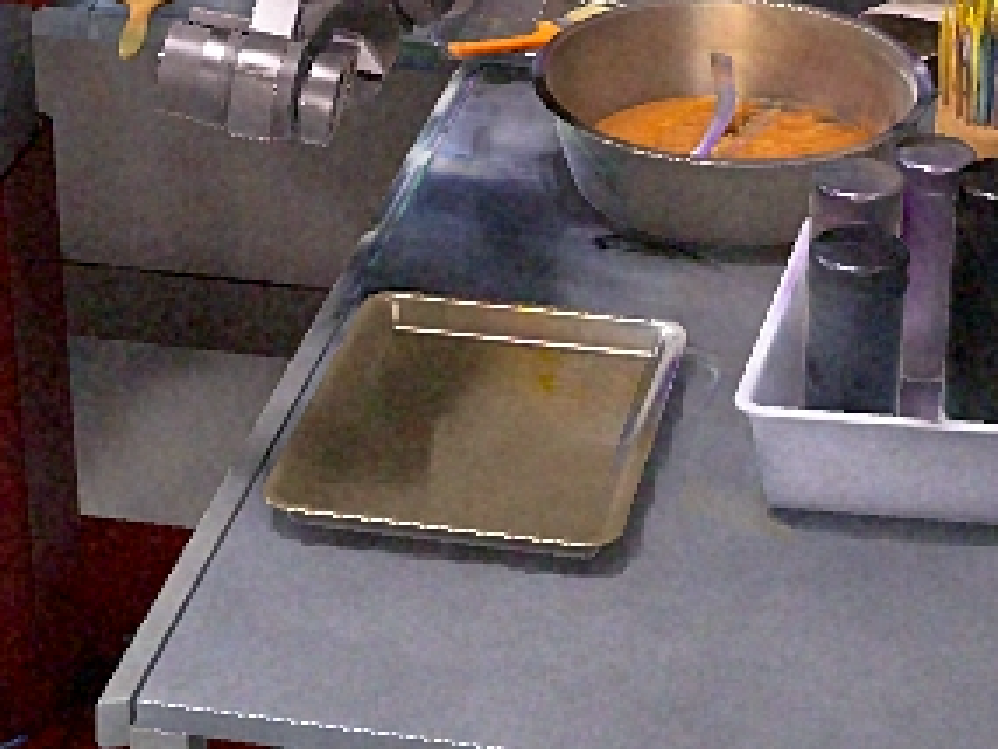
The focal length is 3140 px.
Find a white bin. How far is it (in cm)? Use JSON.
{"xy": [894, 460], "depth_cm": 217.2}
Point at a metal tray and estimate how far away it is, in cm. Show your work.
Location: (558, 386)
Opposite edges: (308, 399), (650, 441)
Size in the image = √((650 - 308)² + (441 - 399)²) = 345 px
Physical size ≈ 25.3 cm
Distance from the camera = focal length · physical size / size in the image = 3140 · 25.3 / 345 = 230.3 cm
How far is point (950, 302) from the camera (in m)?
2.269
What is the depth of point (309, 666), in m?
2.035
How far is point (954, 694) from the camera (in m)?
2.017
